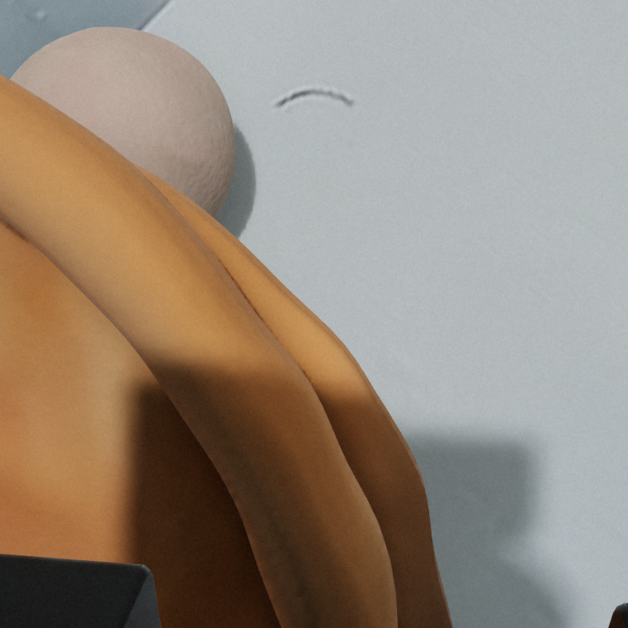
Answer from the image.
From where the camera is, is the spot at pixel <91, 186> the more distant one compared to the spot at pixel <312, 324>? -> No.
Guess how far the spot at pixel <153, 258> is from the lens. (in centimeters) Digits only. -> 10.9
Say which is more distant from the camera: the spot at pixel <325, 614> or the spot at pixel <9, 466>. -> spot at pixel <9, 466>
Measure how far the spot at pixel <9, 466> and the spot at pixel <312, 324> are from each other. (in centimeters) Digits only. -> 5.8
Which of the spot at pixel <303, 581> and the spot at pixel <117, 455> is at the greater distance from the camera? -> spot at pixel <117, 455>
